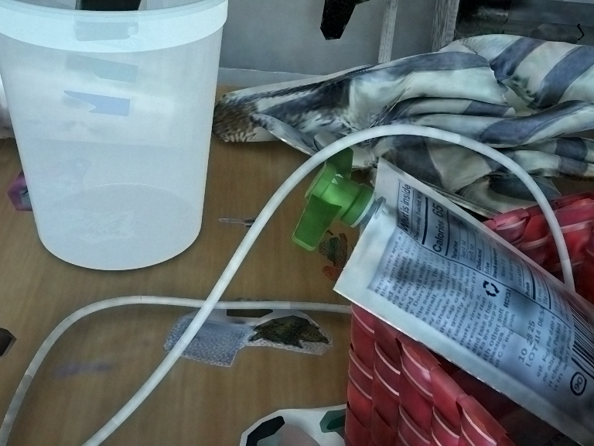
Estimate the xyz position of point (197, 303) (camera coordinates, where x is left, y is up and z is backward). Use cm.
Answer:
(4.7, -3.8, -38.5)

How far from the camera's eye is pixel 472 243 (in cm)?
28.4

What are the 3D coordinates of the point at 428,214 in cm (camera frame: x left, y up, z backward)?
(-4.7, 0.3, -28.8)

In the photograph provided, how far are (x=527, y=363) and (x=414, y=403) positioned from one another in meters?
0.039

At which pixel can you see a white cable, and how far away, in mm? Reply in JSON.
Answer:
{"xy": [121, 418], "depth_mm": 277}

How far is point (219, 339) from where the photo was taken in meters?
0.371

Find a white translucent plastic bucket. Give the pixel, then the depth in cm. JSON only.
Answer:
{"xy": [122, 186], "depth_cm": 37.8}

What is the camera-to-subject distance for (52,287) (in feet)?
1.297

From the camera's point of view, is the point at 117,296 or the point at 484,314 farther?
the point at 117,296

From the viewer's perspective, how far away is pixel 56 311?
38.1cm

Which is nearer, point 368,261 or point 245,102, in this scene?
point 368,261

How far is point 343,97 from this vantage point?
20.21 inches

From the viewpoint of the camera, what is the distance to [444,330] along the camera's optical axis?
0.250 meters

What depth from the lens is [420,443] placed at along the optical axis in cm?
25.6

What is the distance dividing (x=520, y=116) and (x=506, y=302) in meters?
0.280

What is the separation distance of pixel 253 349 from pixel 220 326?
0.022 m

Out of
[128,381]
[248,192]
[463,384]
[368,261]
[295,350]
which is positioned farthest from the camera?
[248,192]

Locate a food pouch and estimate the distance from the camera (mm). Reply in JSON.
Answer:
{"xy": [408, 279], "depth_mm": 253}

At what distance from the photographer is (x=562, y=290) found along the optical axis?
0.301 meters

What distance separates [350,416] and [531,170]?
237mm
